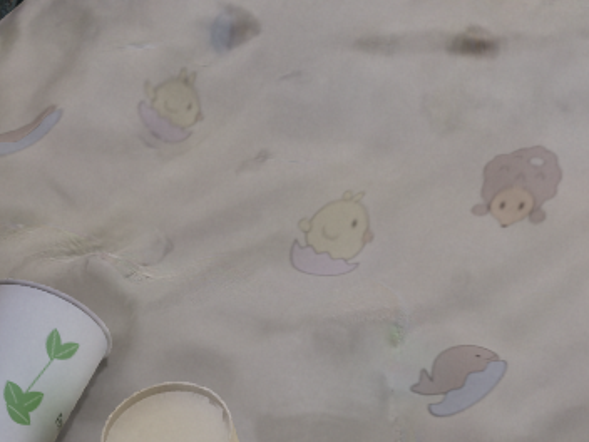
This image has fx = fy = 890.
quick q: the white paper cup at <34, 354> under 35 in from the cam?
Yes

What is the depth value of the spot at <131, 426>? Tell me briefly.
That's 14.7 in.

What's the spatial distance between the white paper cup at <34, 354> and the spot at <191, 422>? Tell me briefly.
3.8 in or so.

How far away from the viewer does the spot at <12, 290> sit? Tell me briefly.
I'd estimate 17.4 in.

